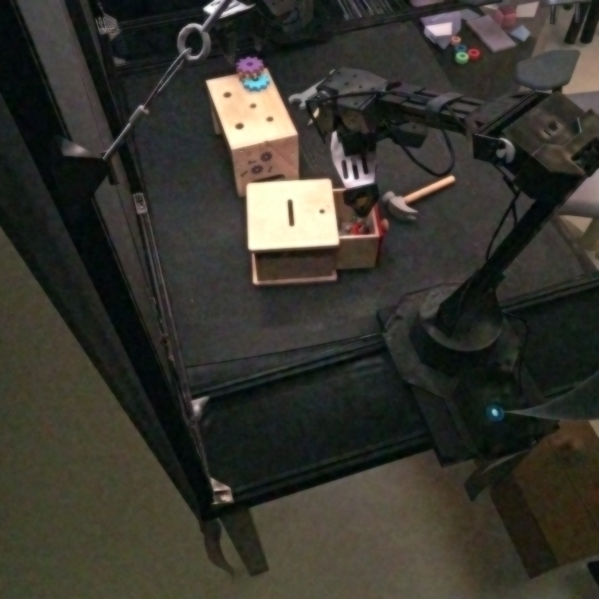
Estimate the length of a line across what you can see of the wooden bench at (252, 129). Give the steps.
True size: about 13.5 cm
Opposite edges: (224, 138), (290, 118)
Size in the image = sqrt((290 - 224)^2 + (138 - 118)^2) = 69 px
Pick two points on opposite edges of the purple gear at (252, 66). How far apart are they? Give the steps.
True size: about 5.3 cm
Opposite edges: (236, 66), (263, 66)
Size in the image = 263 - 236 = 27 px
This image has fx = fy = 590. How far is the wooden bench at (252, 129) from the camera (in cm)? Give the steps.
Distance = focal length * true size / size in the image = 590 * 13.5 / 69 = 115.4 cm
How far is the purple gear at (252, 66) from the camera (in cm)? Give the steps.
Distance = focal length * true size / size in the image = 590 * 5.3 / 27 = 115.8 cm
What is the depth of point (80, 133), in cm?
63.8
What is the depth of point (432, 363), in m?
0.906
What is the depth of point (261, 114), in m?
1.106
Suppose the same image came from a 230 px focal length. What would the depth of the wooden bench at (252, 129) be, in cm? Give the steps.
Distance = focal length * true size / size in the image = 230 * 13.5 / 69 = 45.0 cm
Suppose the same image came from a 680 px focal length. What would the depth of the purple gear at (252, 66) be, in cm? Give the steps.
Distance = focal length * true size / size in the image = 680 * 5.3 / 27 = 133.5 cm
